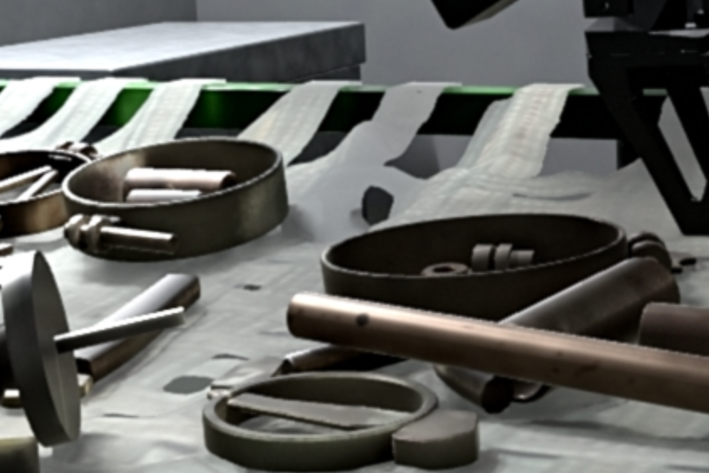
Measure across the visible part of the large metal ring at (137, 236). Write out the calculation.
Actual span ≈ 12.7 cm
Edges: (65, 214), (286, 185)
Apparent span = √((286 - 65)² + (214 - 185)²) = 223 px
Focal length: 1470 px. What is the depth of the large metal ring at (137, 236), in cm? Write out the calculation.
Distance = focal length · actual span / apparent span = 1470 · 12.7 / 223 = 83.7 cm
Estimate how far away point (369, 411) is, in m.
0.539
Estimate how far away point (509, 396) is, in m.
0.576
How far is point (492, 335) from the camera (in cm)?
56.4
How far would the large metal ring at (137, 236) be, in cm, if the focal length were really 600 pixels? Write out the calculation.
Distance = focal length · actual span / apparent span = 600 · 12.7 / 223 = 34.2 cm
